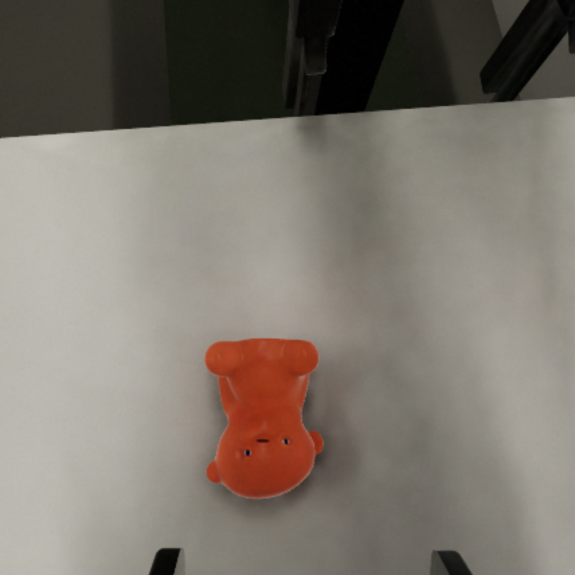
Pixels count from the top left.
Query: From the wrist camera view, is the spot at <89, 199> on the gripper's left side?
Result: Yes.
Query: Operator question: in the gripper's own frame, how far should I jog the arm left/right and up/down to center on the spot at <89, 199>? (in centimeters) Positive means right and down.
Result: [-12.8, -11.7]
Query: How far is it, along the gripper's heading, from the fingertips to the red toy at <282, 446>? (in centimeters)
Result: 8.6
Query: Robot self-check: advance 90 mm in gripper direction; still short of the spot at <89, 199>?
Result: Yes.
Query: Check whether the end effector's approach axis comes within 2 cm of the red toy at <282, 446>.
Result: Yes.
